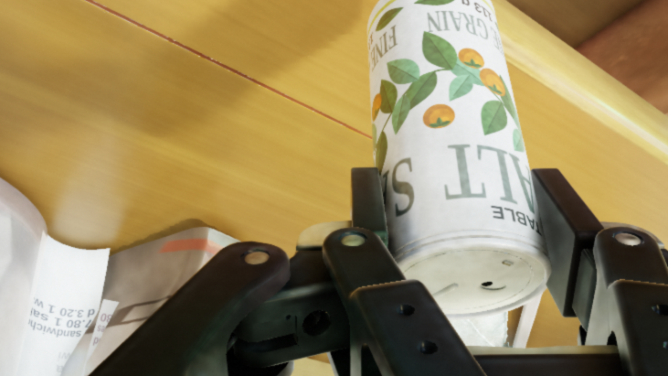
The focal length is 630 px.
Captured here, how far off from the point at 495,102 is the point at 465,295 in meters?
0.049

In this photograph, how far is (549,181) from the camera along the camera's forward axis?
154 millimetres

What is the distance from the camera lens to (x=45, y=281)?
0.417 meters

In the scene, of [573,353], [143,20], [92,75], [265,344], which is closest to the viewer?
[573,353]

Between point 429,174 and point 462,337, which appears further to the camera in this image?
point 462,337

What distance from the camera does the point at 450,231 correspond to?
138 millimetres

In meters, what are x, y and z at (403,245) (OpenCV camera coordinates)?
(0.016, 0.013, 0.144)

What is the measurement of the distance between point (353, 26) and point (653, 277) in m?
0.186

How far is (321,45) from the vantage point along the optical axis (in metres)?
0.278

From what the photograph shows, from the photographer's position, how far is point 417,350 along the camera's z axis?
8.6cm

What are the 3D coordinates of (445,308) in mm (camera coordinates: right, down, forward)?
(29, 32, 165)

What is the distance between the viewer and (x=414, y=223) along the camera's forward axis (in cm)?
14.4

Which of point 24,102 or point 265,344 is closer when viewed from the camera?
point 265,344

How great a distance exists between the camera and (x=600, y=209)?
1.249ft

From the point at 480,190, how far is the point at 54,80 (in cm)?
23.6

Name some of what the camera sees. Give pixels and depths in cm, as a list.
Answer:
- white cylindrical container (457, 87): 16.1 cm

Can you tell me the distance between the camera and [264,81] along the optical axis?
0.299 metres

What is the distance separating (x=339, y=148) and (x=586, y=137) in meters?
0.128
